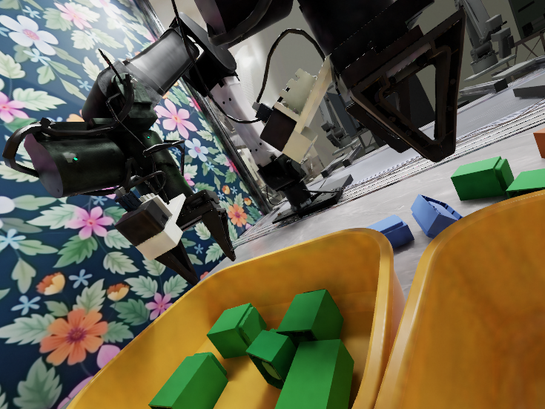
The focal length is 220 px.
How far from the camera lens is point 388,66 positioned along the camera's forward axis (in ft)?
0.403

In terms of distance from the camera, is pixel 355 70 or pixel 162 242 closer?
pixel 355 70

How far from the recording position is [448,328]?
0.085 m

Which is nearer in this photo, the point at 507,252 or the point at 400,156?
the point at 507,252

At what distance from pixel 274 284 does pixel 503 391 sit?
182 millimetres

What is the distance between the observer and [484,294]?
0.103 meters

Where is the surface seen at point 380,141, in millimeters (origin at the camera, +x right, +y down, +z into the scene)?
(921, -526, 1777)

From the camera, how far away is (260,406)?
0.509ft

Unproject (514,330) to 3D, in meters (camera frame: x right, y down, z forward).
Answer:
(0.124, 0.064, 0.099)

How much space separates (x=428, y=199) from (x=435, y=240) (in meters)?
0.159

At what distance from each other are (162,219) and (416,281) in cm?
21.9

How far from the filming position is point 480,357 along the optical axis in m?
0.089

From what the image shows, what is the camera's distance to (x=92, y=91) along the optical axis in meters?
0.294

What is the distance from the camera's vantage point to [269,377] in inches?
6.68

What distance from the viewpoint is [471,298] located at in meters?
0.101

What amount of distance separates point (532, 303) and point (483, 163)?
7.10 inches

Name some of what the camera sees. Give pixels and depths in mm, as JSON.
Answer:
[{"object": "green toy brick", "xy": [246, 323], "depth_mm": 211}]

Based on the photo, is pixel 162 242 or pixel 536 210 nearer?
pixel 536 210
